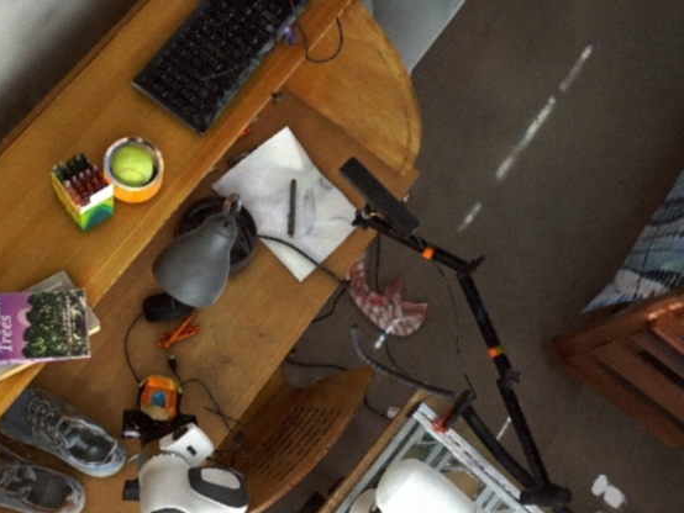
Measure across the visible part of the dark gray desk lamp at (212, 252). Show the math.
True span ≈ 16.3 cm
Edge pixels: (177, 221), (236, 274)
Span in the image = √((236 - 177)² + (274 - 221)²) = 79 px
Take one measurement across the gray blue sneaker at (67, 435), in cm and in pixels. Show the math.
True span ≈ 8.5 cm
Edge pixels: (58, 456), (79, 413)
Span in the image = √((79 - 58)² + (456 - 413)²) = 48 px
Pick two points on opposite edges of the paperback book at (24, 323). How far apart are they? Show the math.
True span ≈ 9.9 cm
Edge pixels: (23, 292), (27, 362)
Span in the image = √((27 - 23)² + (362 - 292)²) = 70 px
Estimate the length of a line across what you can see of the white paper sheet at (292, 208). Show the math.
True span ≈ 27.6 cm
Edge pixels: (248, 155), (330, 253)
Span in the image = √((330 - 248)² + (253 - 155)²) = 128 px
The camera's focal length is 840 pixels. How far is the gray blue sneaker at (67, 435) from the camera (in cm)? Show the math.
Distance from the camera = focal length · true span / span in the image = 840 · 8.5 / 48 = 148.8 cm
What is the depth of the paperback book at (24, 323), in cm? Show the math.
Distance from the camera = focal length · true span / span in the image = 840 · 9.9 / 70 = 118.8 cm
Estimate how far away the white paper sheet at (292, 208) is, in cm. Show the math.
Distance from the camera = focal length · true span / span in the image = 840 · 27.6 / 128 = 181.1 cm
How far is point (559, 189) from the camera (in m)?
2.83
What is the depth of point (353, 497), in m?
1.61
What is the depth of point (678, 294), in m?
2.07
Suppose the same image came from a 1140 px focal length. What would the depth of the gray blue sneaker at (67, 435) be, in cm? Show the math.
Distance from the camera = focal length · true span / span in the image = 1140 · 8.5 / 48 = 201.9 cm
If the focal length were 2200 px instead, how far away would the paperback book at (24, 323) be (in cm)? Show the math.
Distance from the camera = focal length · true span / span in the image = 2200 · 9.9 / 70 = 311.1 cm
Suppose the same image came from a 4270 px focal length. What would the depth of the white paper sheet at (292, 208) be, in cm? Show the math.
Distance from the camera = focal length · true span / span in the image = 4270 · 27.6 / 128 = 920.7 cm
